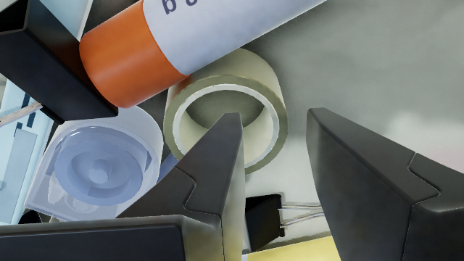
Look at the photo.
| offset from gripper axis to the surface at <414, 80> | Right: 44 mm and up: 4 mm. |
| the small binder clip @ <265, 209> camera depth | 150 mm. |
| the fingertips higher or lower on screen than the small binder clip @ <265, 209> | Higher. |
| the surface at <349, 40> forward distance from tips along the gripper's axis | 20 mm. |
